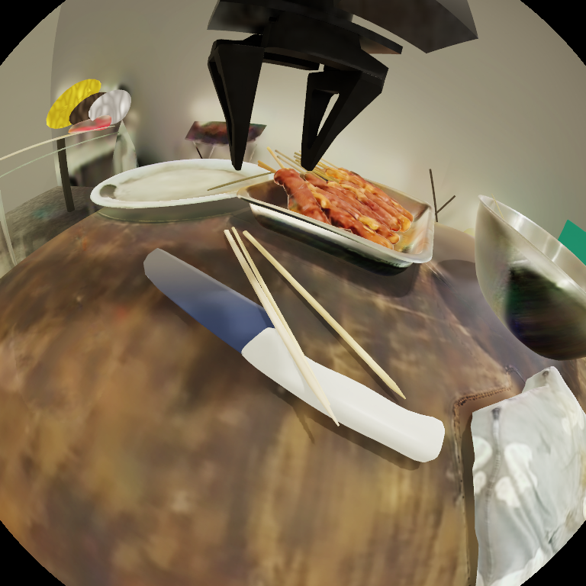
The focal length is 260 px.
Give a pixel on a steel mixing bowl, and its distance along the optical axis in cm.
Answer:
(540, 264), 12.5 cm

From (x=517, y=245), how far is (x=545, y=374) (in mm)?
102

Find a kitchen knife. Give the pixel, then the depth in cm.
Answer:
[268, 356], 13.1 cm

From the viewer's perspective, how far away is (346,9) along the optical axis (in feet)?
0.134

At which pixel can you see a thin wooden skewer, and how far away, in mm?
[320, 397], 110 mm

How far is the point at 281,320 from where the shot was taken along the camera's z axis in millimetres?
154

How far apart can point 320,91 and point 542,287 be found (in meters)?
0.219

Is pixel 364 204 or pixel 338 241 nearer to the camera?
pixel 338 241

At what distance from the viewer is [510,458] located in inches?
3.04

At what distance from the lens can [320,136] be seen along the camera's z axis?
0.142 m

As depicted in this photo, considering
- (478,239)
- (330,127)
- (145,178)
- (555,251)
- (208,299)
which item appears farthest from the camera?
(145,178)

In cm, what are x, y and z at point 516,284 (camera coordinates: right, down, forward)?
(18.4, -0.7, 15.3)

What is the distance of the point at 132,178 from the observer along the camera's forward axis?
1.208ft

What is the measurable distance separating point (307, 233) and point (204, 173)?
300mm

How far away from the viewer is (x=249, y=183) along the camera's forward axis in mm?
388

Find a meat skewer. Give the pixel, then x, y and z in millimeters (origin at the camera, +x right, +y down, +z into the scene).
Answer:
(297, 202), at (5, -101, 272)

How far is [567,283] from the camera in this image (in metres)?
0.106

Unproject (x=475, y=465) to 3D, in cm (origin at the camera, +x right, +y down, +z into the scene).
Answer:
(10.7, 10.1, 9.7)

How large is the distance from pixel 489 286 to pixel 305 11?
25.8 centimetres

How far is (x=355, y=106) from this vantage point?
4.66 inches

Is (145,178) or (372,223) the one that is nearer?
(372,223)
